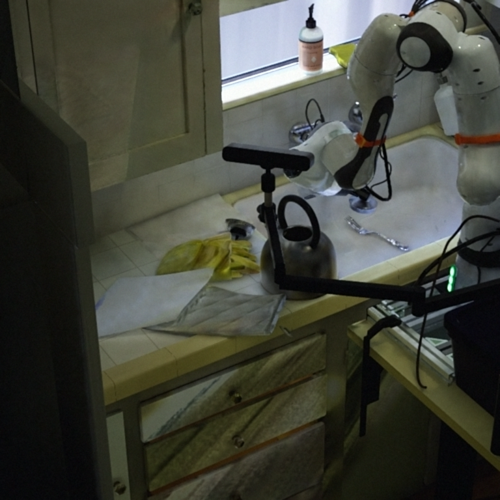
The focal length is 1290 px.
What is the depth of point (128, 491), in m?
3.059
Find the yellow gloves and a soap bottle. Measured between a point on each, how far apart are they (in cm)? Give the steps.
Yellow gloves: pixel (233, 253), depth ≈ 322.5 cm
Soap bottle: pixel (312, 59), depth ≈ 348.3 cm
Difference in the image plane ≈ 56.2 cm
Depth difference = 348.3 − 322.5 = 25.8 cm
Distance = √(difference in the image plane² + depth difference²) = √(56.2² + 25.8²) = 61.8 cm
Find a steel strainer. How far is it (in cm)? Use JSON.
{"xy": [241, 231], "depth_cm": 330.3}
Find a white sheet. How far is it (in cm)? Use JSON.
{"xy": [153, 291], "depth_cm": 311.9}
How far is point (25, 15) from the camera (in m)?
2.585
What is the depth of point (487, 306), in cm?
278.2
